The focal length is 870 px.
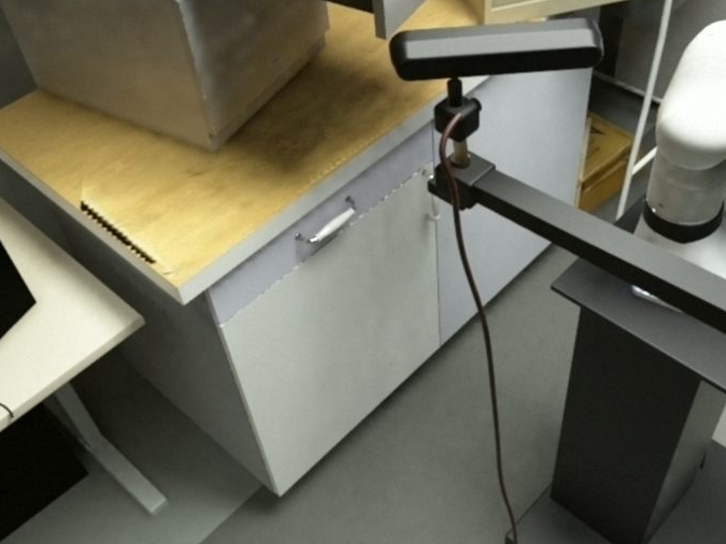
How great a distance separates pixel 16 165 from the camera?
165.4 centimetres

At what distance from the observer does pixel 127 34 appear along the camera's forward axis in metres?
1.495

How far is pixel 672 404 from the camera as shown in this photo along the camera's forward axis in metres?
1.418

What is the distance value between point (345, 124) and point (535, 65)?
0.952m

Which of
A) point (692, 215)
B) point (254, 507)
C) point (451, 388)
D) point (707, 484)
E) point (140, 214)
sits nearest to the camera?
point (692, 215)

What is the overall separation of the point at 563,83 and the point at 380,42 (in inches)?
19.85

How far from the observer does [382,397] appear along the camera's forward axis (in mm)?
2161

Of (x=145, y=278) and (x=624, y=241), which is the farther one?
(x=145, y=278)

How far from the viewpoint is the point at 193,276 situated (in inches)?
55.38

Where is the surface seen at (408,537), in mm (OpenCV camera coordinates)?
(108, 628, 2035)

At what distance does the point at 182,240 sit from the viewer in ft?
4.792

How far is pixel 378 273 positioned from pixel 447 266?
0.281 metres

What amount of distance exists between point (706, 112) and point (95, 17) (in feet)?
3.335

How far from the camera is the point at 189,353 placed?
1803 mm

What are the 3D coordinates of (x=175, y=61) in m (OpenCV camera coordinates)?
(-0.311, -0.350, 1.474)

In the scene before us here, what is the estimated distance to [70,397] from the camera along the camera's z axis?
2.083 m
